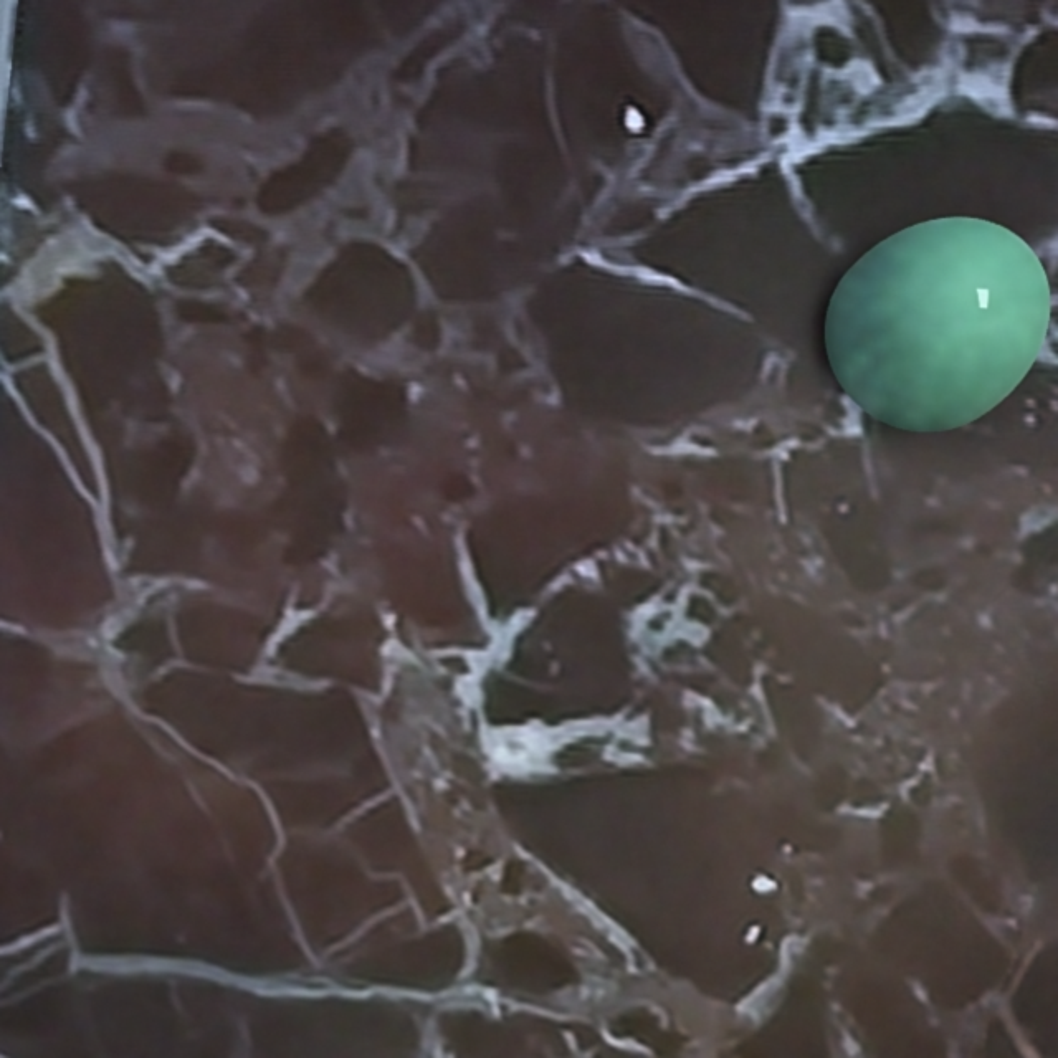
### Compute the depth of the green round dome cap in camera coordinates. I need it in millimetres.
~346 millimetres.

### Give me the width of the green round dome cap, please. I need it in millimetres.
~67 millimetres.

